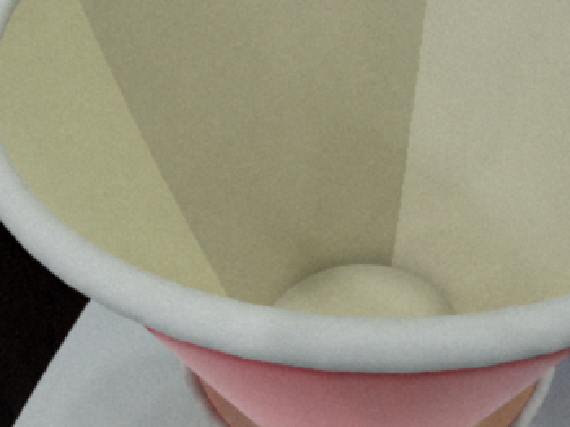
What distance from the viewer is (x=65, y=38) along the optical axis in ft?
0.23

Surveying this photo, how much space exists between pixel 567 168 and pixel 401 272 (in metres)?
0.08

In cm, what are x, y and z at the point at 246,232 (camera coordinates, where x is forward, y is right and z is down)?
(13.9, -1.0, 0.5)

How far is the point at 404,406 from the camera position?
48 mm

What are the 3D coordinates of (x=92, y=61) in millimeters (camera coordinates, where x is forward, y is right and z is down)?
(76, -29, -22)

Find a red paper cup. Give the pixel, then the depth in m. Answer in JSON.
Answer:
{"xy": [336, 184], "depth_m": 0.144}

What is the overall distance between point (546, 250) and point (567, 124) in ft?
0.09

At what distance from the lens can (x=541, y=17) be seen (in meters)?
0.09

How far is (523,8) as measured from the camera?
8.8cm

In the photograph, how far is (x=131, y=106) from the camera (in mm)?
88

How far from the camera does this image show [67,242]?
1.33 inches

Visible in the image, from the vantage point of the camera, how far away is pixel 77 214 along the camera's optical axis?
63 millimetres

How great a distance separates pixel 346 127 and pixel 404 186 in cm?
2.4

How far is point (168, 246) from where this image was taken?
104 millimetres

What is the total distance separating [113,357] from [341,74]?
208 millimetres
